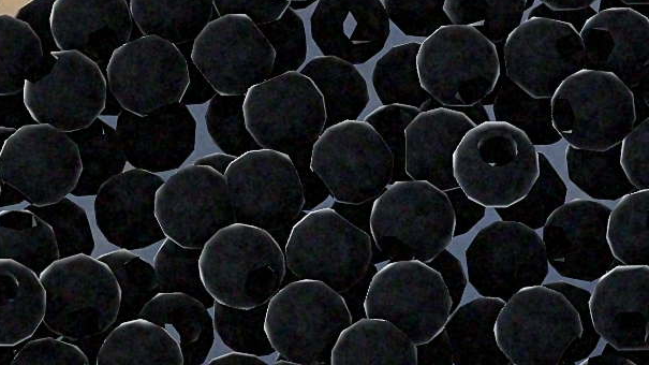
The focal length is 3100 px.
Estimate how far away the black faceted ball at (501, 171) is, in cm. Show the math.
True span: about 1.4 cm
Endpoints: (472, 129), (520, 200)
Span in the image = sqrt((520 - 472)^2 + (200 - 129)^2) = 86 px
Distance from the camera = focal length * true span / span in the image = 3100 * 1.4 / 86 = 50.5 cm
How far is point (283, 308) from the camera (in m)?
0.511
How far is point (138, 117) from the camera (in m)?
0.541
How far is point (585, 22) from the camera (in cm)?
54.8
